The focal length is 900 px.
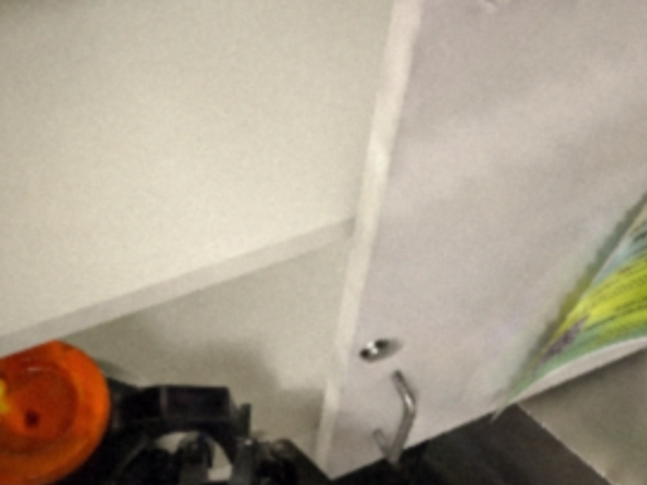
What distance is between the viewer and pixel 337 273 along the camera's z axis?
0.777 m

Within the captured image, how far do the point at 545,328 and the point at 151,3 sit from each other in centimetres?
36.4

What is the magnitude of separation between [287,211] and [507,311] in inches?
8.44

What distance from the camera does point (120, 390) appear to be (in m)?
0.522

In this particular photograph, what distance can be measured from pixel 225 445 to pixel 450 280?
16.9cm

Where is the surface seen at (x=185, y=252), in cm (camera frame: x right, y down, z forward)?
(-6.8, 0.5, 44.1)

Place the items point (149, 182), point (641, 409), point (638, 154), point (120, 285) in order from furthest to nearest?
point (641, 409), point (638, 154), point (149, 182), point (120, 285)

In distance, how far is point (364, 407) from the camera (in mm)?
636

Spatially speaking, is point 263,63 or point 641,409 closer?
point 263,63

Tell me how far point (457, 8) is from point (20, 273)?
24.0 centimetres

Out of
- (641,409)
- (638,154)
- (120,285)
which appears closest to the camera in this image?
(120,285)

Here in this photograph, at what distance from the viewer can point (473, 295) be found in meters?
0.558

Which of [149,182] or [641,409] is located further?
[641,409]

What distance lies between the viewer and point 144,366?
0.714 metres

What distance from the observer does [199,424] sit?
517 mm

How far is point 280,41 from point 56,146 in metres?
0.146

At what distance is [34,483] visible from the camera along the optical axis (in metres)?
0.476

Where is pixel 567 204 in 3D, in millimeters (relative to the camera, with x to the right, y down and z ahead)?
(138, -22, 511)

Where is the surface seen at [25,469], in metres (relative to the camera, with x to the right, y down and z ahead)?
(-0.159, 0.121, 0.473)

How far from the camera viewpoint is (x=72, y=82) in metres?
0.499

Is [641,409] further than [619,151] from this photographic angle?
Yes

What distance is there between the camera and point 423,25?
331 millimetres

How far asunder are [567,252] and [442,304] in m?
0.088
